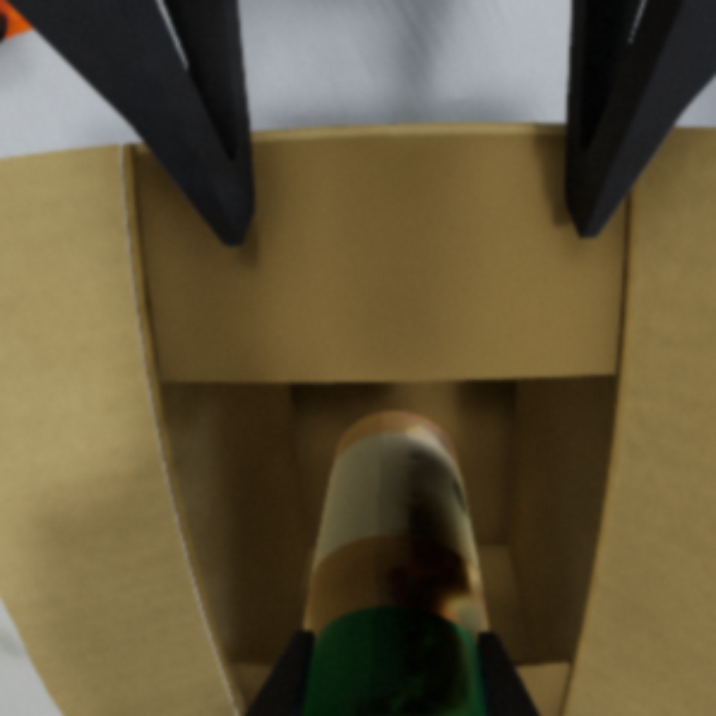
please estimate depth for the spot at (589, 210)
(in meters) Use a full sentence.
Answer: The estimated depth of the spot at (589, 210) from the camera is 0.090m.
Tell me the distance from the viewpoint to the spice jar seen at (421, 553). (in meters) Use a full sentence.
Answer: Relative to the camera, the spice jar seen at (421, 553) sits at a depth of 0.110m.
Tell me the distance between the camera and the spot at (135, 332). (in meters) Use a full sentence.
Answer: The distance from the camera to the spot at (135, 332) is 0.120m.
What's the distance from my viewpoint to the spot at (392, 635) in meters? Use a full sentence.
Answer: The image puts the spot at (392, 635) at a depth of 0.092m.
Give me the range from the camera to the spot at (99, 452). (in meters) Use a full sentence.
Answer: The spot at (99, 452) sits 0.123m from the camera.
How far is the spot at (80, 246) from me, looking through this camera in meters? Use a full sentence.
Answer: Relative to the camera, the spot at (80, 246) sits at a depth of 0.109m.
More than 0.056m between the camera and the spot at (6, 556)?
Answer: yes
